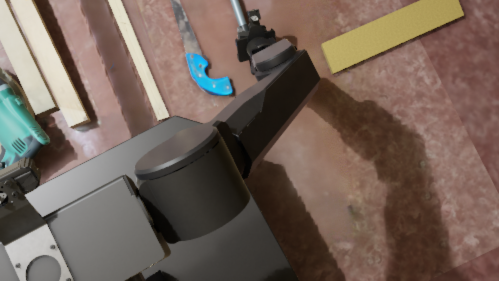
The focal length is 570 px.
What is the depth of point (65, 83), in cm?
138.8
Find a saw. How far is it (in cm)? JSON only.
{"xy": [201, 63], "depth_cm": 146.7}
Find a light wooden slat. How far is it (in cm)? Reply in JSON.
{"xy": [156, 101], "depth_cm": 144.3}
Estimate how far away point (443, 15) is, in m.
1.550
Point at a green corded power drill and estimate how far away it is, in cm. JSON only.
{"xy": [16, 117], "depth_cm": 129.4}
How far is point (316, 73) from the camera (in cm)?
104.8
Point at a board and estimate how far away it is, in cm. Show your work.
Position in the image: (351, 54)
Opposite edges: (386, 15), (398, 45)
Size in the image = √((398 − 386)² + (45 − 15)²) = 32 px
Actual size ≈ 8.8 cm
Distance from the camera = focal length × actual size / size in the image = 570 × 8.8 / 32 = 156.8 cm
